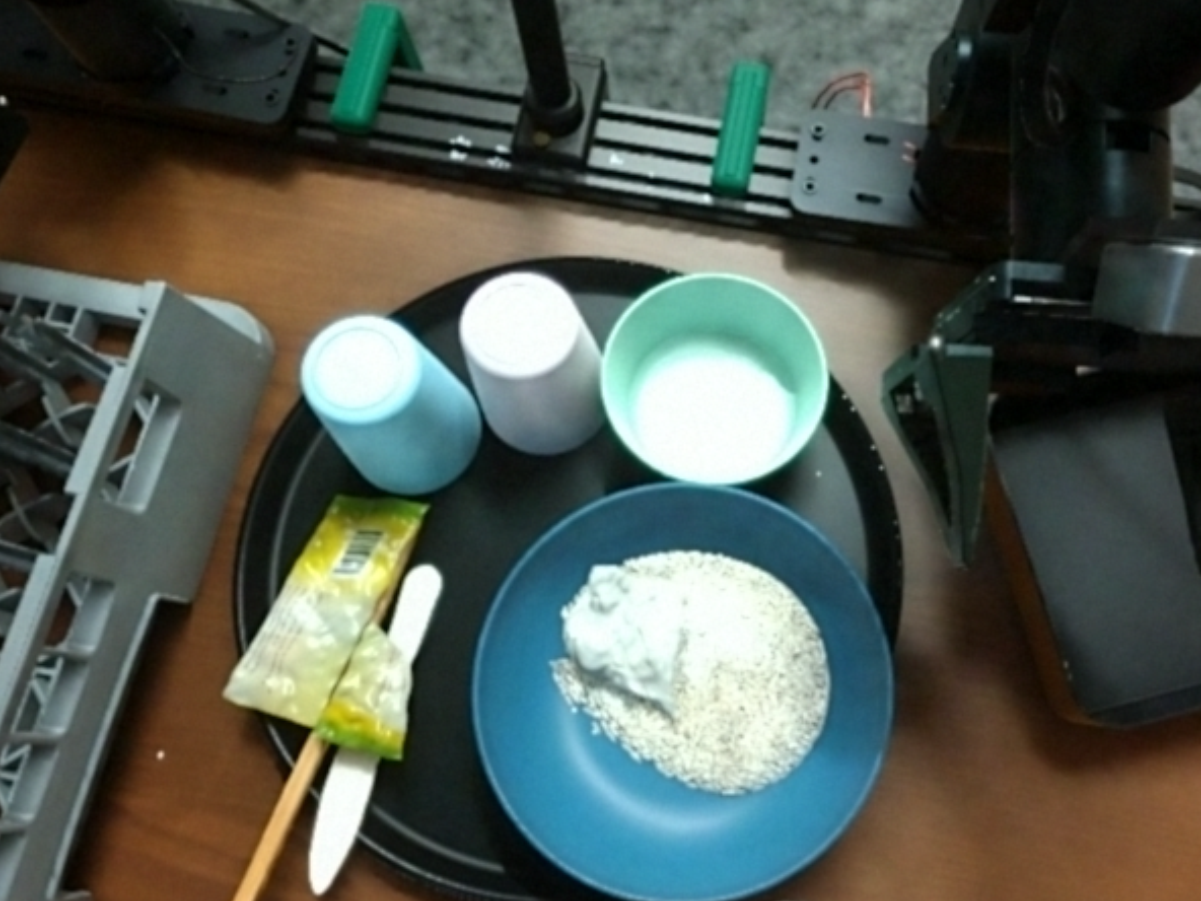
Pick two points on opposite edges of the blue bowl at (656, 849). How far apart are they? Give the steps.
Actual size ≈ 20.5 cm
Opposite edges: (473, 695), (892, 695)
Size in the image = 892 - 473 = 419 px
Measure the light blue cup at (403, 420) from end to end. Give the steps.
Actual size ≈ 10.3 cm
Opposite edges: (318, 335), (458, 475)
Size in the image = √((458 - 318)² + (475 - 335)²) = 198 px
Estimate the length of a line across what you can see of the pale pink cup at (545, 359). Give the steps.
Actual size ≈ 6.4 cm
Opposite edges: (474, 383), (594, 344)
Size in the image = √((594 - 474)² + (383 - 344)²) = 126 px
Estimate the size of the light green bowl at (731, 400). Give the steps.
Actual size ≈ 11.8 cm
Opposite edges: (637, 456), (791, 302)
Size in the image = √((791 - 637)² + (456 - 302)²) = 218 px
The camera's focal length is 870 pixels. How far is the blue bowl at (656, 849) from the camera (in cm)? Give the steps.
Depth = focal length × actual size / size in the image = 870 × 20.5 / 419 = 42.6 cm
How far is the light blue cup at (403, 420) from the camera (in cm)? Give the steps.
Depth = focal length × actual size / size in the image = 870 × 10.3 / 198 = 45.3 cm
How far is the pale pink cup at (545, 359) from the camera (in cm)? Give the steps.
Depth = focal length × actual size / size in the image = 870 × 6.4 / 126 = 44.2 cm
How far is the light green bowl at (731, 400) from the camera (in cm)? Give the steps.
Depth = focal length × actual size / size in the image = 870 × 11.8 / 218 = 47.1 cm
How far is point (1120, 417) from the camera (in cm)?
51.3
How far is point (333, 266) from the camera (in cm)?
53.1
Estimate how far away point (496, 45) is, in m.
1.463
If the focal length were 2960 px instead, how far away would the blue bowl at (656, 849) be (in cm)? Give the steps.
Depth = focal length × actual size / size in the image = 2960 × 20.5 / 419 = 144.8 cm
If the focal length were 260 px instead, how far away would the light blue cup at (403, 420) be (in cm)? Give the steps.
Depth = focal length × actual size / size in the image = 260 × 10.3 / 198 = 13.5 cm
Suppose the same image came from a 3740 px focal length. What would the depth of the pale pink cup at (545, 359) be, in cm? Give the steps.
Depth = focal length × actual size / size in the image = 3740 × 6.4 / 126 = 190.0 cm
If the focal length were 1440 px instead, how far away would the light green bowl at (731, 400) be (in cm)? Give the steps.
Depth = focal length × actual size / size in the image = 1440 × 11.8 / 218 = 77.9 cm
